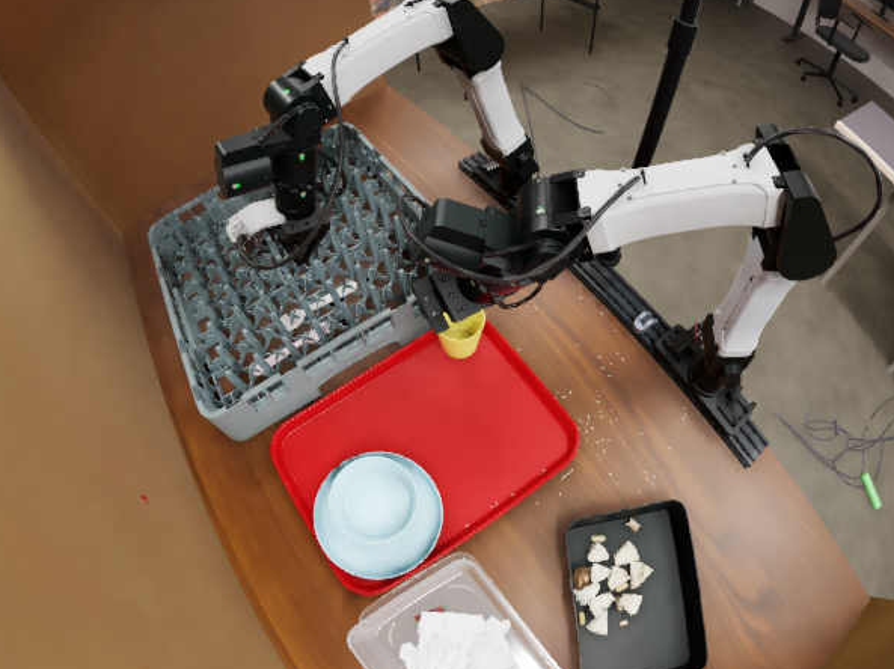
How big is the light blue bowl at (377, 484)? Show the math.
True size ~ 11.9 cm
Edge pixels: (329, 500), (417, 500)
Apparent size = 417 - 329 = 88 px
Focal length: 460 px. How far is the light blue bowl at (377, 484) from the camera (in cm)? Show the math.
Distance from the camera = focal length * true size / apparent size = 460 * 11.9 / 88 = 62.2 cm
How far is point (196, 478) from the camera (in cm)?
69.1
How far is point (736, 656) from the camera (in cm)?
46.3
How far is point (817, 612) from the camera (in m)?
0.458
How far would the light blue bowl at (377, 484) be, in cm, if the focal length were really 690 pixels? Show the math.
Distance from the camera = focal length * true size / apparent size = 690 * 11.9 / 88 = 93.3 cm
